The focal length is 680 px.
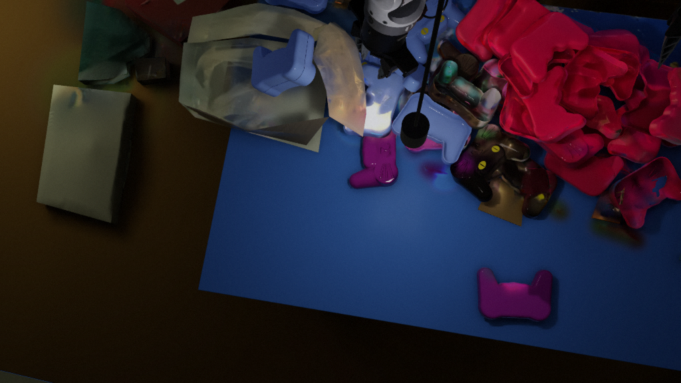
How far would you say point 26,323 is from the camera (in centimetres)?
166.5

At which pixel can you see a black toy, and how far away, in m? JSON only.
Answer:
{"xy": [474, 175], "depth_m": 1.131}

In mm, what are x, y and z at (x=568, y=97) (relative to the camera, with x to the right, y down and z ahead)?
(382, -157, 1132)

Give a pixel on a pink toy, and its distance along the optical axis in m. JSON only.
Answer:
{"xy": [535, 42], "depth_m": 1.124}

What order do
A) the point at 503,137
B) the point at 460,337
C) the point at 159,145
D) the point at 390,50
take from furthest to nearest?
the point at 159,145 → the point at 460,337 → the point at 503,137 → the point at 390,50

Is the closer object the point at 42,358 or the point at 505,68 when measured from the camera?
the point at 505,68

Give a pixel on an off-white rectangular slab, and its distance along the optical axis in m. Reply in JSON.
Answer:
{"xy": [78, 140], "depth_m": 1.654}

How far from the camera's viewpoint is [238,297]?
5.396 feet

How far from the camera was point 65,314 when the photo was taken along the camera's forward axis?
166.3 centimetres

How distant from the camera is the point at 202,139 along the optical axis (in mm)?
1711

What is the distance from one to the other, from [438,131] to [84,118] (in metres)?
0.95

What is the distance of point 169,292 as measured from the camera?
165.6cm

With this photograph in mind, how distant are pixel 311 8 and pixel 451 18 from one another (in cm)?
25.0

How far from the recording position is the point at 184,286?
1656 millimetres

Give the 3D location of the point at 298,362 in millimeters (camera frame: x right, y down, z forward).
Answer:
(-99, 407, 1613)

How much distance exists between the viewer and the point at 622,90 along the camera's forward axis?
1137 mm

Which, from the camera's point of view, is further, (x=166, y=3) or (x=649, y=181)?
(x=166, y=3)

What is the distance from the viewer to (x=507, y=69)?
114.9 cm

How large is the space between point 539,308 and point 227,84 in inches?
26.20

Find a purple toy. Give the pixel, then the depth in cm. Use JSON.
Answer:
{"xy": [497, 298], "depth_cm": 112.0}

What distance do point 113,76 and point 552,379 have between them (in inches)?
51.27
